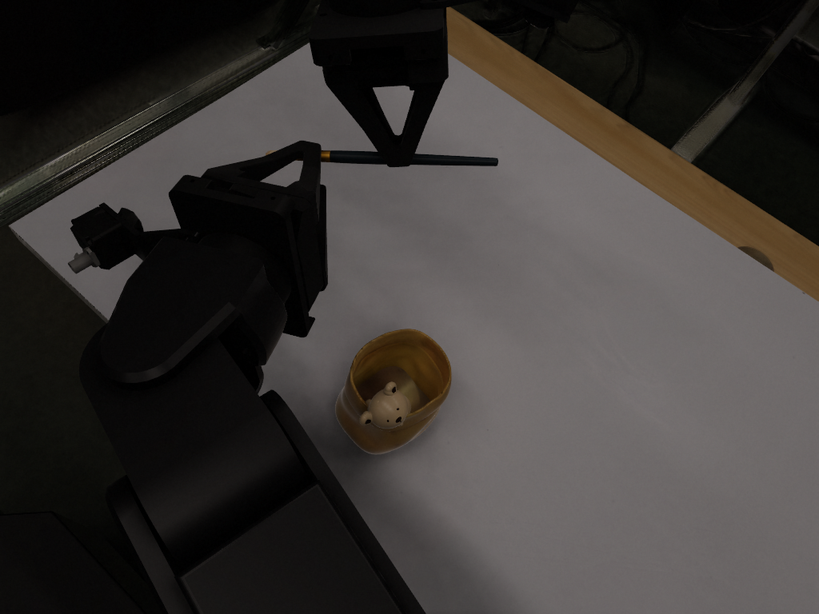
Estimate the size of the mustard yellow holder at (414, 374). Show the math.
Real size ≈ 10.2 cm
Opposite edges: (347, 434), (438, 344)
Size in the image = √((438 - 347)² + (434 - 344)²) = 128 px
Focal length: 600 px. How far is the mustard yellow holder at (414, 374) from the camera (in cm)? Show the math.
Depth = focal length · real size / size in the image = 600 · 10.2 / 128 = 47.8 cm
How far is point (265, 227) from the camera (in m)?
0.305
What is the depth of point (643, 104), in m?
1.785
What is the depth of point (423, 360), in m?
0.488
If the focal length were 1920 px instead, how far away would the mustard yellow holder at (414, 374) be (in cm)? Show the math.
Depth = focal length · real size / size in the image = 1920 · 10.2 / 128 = 153.0 cm
